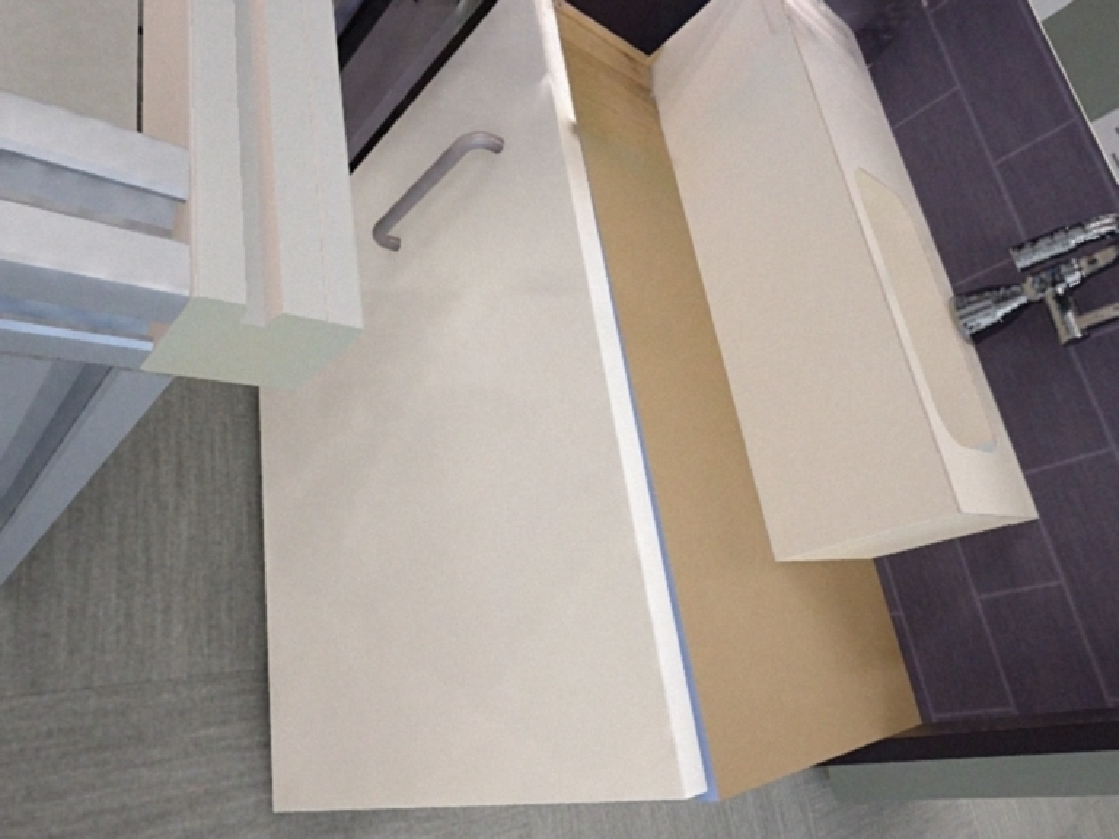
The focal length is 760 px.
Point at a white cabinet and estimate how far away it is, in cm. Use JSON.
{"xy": [512, 535], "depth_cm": 40.7}
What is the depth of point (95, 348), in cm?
17.3
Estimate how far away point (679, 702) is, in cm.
32.5
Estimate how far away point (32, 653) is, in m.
0.54
